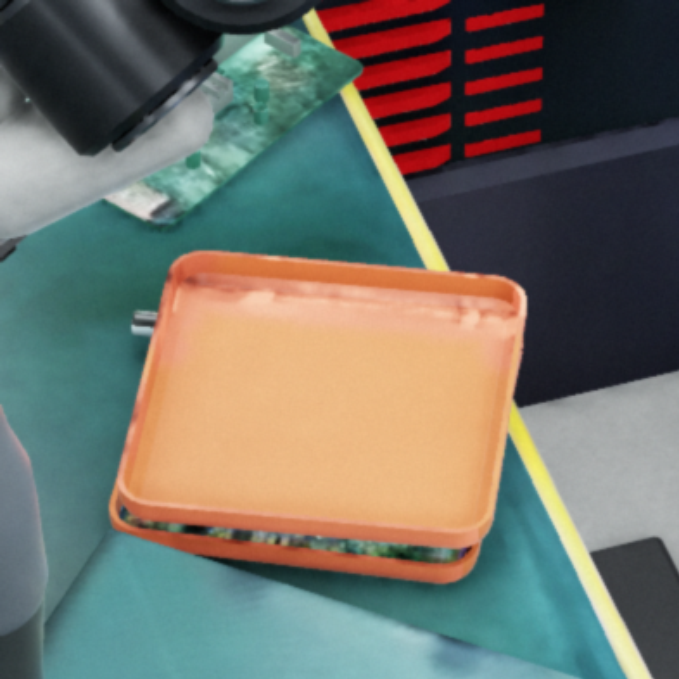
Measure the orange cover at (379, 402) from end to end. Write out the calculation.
Actual span ~ 12.9 cm
Endpoints: (141, 381), (509, 415)
Span in the image = sqrt((509 - 141)**2 + (415 - 381)**2) = 370 px
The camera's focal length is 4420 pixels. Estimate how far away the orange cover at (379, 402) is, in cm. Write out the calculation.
Distance from the camera = focal length * actual span / span in the image = 4420 * 12.9 / 370 = 154.1 cm
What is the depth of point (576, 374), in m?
2.516
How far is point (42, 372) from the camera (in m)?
1.583
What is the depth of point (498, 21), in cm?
233.2
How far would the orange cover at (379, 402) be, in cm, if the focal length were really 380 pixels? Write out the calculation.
Distance from the camera = focal length * actual span / span in the image = 380 * 12.9 / 370 = 13.2 cm
